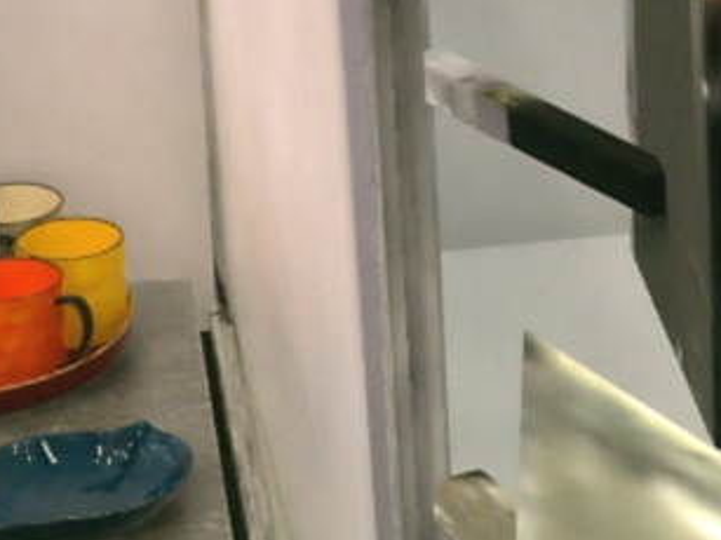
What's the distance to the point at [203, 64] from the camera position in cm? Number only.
369
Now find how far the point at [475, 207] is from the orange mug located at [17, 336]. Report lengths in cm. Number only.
47
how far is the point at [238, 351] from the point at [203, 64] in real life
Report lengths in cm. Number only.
24
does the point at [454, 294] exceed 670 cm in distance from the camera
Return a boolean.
False
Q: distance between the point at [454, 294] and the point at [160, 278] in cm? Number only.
27
